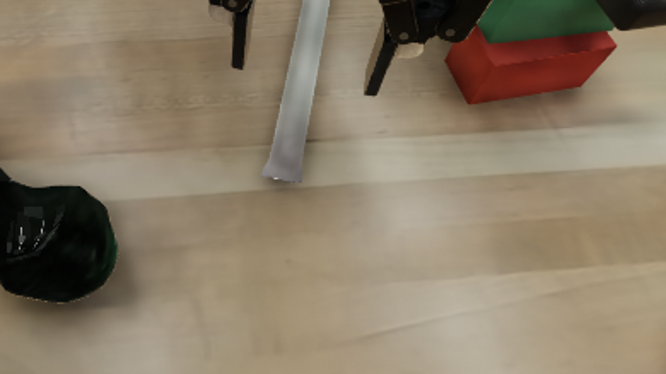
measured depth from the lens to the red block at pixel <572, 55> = 317 millimetres
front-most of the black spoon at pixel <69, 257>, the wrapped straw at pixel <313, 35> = the black spoon
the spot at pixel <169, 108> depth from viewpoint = 296 millimetres
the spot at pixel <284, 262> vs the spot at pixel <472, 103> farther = the spot at pixel <472, 103>
